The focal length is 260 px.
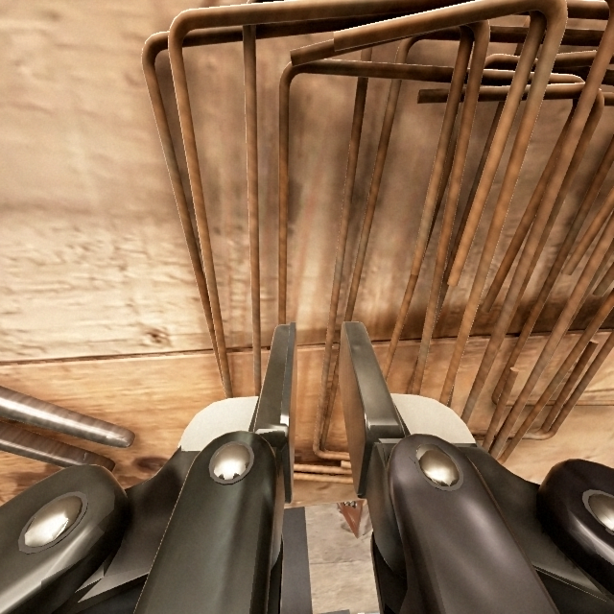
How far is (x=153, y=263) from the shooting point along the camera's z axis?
112mm

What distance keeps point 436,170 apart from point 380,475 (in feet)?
0.314

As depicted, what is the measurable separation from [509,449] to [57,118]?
0.293 m

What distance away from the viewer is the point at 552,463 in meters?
0.209

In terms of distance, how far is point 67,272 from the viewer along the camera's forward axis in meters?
0.111

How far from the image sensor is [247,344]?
13.5cm

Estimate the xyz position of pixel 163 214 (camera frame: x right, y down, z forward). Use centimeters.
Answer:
(-5.9, -3.8, 10.5)

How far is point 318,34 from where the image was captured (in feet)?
0.281

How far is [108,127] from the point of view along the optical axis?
0.091 m

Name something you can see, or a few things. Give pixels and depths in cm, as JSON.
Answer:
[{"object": "rusty stirrup", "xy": [441, 11], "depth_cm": 6.5}]

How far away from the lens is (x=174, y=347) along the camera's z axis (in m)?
0.131

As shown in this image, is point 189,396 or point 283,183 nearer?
point 283,183

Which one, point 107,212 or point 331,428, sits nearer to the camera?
point 107,212

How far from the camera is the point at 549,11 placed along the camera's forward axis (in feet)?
0.204

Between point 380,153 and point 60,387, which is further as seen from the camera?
point 60,387

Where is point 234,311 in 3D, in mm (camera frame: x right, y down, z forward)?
(-36, 2, 126)

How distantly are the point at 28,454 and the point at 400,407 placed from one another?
7.84 inches

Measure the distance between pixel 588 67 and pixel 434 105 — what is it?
49mm
